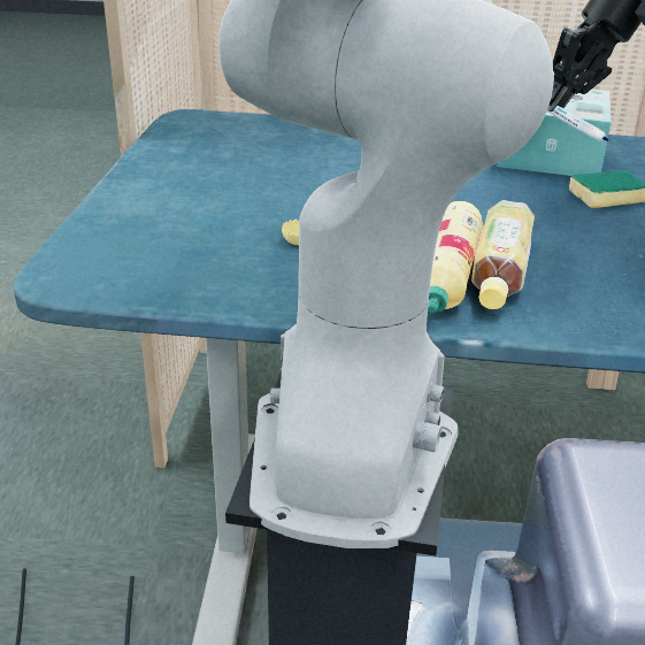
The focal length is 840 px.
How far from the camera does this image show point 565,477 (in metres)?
0.70

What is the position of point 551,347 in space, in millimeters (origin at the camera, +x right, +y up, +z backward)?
(248, -27, -910)

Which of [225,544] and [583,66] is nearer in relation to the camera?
[583,66]

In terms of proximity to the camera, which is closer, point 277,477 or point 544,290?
point 277,477

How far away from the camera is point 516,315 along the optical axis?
0.96 meters

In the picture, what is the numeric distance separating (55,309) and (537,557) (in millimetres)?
583

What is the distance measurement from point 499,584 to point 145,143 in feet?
3.03

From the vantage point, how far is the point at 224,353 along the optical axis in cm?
131.8

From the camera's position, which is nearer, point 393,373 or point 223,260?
point 393,373

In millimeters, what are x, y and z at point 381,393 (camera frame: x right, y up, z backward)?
(47, -57, -670)

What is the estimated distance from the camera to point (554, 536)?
0.67 meters

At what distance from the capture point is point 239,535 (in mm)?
1535

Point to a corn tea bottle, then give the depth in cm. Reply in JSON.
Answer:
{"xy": [504, 235], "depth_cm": 100.1}

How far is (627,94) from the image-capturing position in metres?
1.69

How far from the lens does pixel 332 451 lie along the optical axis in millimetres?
656

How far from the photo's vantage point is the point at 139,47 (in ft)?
4.67

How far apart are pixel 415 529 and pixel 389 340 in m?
0.15

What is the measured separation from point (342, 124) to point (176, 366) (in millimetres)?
1311
